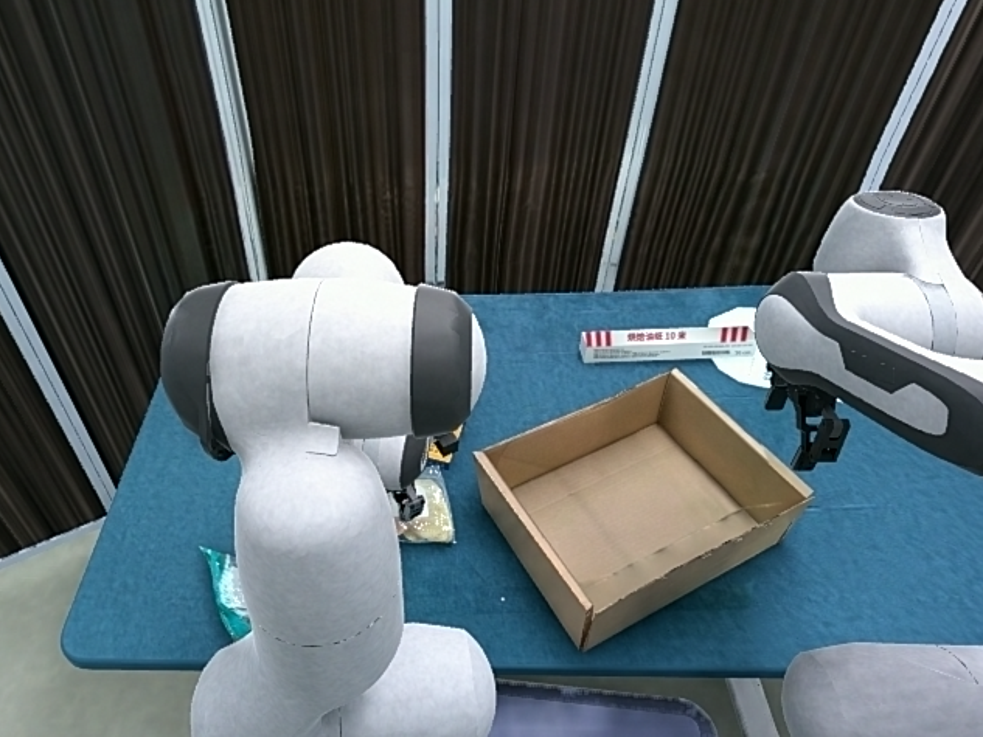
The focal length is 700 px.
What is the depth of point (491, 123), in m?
1.428
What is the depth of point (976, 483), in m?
1.144
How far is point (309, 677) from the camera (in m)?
0.470
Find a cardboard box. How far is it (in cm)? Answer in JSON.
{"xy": [603, 528], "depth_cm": 109.5}
